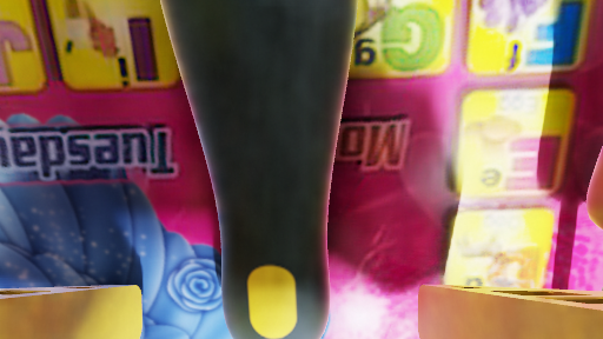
Camera-to-spot at (276, 187) range? Use centimetres.
Answer: 6 centimetres
I need to know: is the spot at (490, 127) over 5 centimetres from the camera?
Answer: yes
distance from camera to the spot at (71, 54)? Use centimetres.
Answer: 7 centimetres
Estimate the camera's range to the spot at (111, 147). Use centimetres.
Answer: 8 centimetres
Can you tell how far the spot at (222, 210) is from the camera? Use centimetres.
Answer: 6 centimetres
Let me know the depth of the spot at (452, 28). Use centimetres.
Answer: 7 centimetres
Now find how far the spot at (452, 28) is from the spot at (5, 154). Use centimetres.
Answer: 12 centimetres
